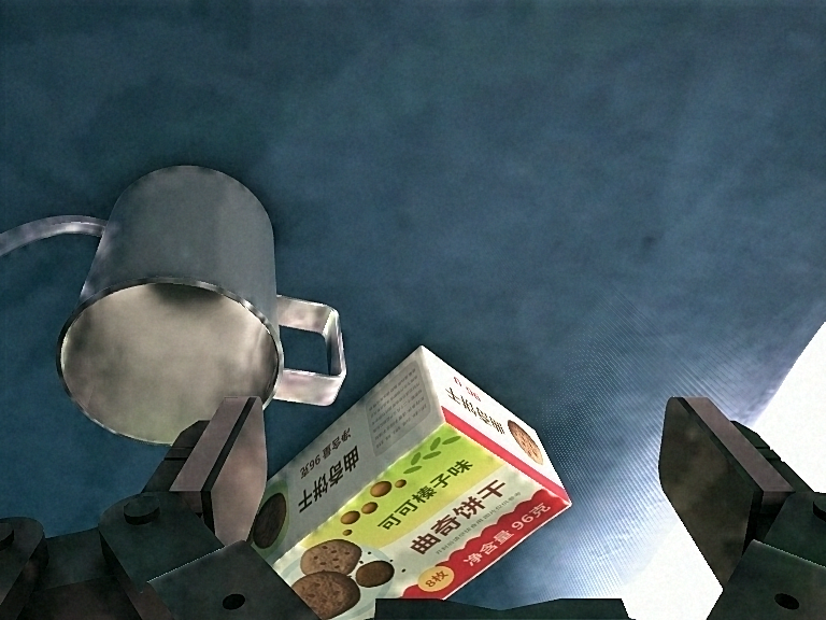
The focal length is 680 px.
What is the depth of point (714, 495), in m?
0.12
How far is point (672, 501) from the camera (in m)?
0.14
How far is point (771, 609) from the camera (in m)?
0.07
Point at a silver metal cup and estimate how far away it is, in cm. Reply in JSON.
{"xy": [153, 289], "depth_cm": 28.2}
